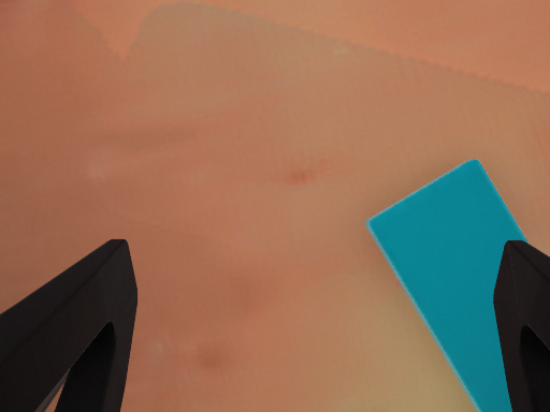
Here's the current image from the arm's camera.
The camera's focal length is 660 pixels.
point (x=512, y=346) range from camera ... 10.7 cm.
point (x=464, y=365) range from camera ... 21.3 cm.
point (x=18, y=330) range from camera ... 7.8 cm.
point (x=463, y=338) range from camera ... 21.3 cm.
point (x=20, y=399) range from camera ... 7.5 cm.
point (x=480, y=233) range from camera ... 21.4 cm.
